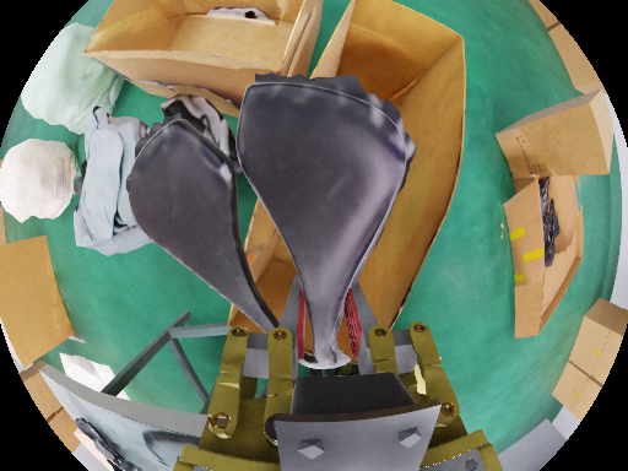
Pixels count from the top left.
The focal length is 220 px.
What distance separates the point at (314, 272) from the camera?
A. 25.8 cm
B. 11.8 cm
B
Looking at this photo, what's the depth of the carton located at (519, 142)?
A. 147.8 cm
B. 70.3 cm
B
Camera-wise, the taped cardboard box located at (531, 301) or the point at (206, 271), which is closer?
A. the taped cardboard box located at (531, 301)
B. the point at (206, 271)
B
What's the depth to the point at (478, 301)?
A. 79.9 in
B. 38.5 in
B
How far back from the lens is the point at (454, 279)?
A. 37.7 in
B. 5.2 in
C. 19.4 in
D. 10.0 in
A
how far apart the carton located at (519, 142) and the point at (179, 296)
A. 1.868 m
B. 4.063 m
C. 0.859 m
A
